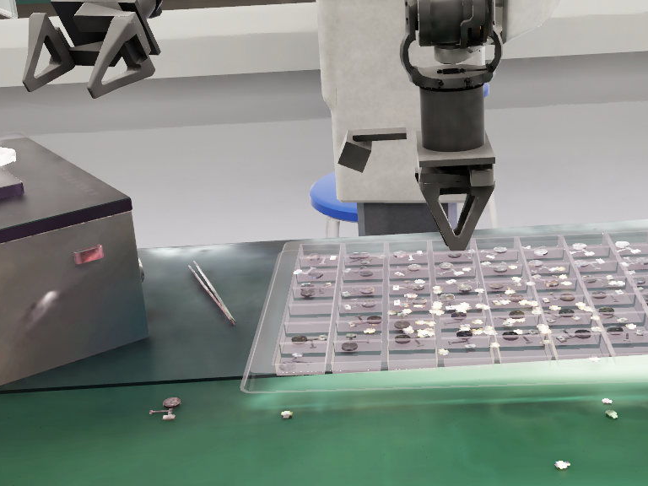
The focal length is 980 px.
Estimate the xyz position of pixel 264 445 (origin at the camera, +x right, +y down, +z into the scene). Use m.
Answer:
(-0.040, 0.135, 0.658)

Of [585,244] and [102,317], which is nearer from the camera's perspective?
[102,317]

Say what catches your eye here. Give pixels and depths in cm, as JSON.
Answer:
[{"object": "gridded tray", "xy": [370, 359], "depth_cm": 74.8}]

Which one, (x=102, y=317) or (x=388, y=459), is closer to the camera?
(x=388, y=459)

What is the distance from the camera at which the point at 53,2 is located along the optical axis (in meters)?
1.010

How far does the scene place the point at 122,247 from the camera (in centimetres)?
77.6

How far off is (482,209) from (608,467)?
0.329 m

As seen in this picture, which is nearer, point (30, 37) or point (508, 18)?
point (508, 18)

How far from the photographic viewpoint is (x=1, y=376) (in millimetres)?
750

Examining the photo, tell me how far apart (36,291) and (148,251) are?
0.251 m

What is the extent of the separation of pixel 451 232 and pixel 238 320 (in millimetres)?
216

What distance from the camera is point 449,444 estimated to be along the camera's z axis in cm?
64.4

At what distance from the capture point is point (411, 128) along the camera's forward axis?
3.719 feet

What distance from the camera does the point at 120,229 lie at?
77.1cm

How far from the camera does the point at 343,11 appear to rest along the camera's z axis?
43.19 inches

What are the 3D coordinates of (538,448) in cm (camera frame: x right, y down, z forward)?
(13.9, 13.3, 63.2)

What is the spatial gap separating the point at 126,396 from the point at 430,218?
55.3cm

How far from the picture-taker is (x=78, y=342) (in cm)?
77.8
